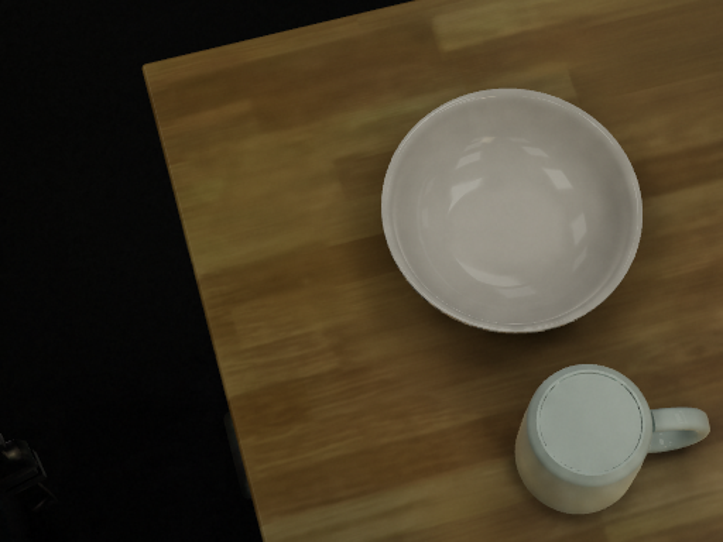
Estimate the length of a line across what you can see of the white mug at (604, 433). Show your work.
Actual span ≈ 7.1 cm
Edge pixels: (559, 371), (635, 477)
Span in pixels = √((635 - 559)² + (477 - 371)²) = 130 px
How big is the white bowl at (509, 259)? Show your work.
Actual span ≈ 15.7 cm
Edge pixels: (381, 211), (642, 211)
Span in pixels = 642 - 381 = 261 px
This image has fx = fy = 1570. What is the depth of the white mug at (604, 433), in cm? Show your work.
Distance = focal length · actual span / span in pixels = 1570 · 7.1 / 130 = 85.7 cm
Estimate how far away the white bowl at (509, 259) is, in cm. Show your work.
Distance = focal length · actual span / span in pixels = 1570 · 15.7 / 261 = 94.4 cm
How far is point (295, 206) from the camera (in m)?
0.989
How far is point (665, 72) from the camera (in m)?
1.023
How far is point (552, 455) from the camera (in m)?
0.852
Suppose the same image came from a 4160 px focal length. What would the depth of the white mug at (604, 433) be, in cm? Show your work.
Distance = focal length · actual span / span in pixels = 4160 · 7.1 / 130 = 227.2 cm
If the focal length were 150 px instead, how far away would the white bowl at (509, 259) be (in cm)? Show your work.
Distance = focal length · actual span / span in pixels = 150 · 15.7 / 261 = 9.0 cm
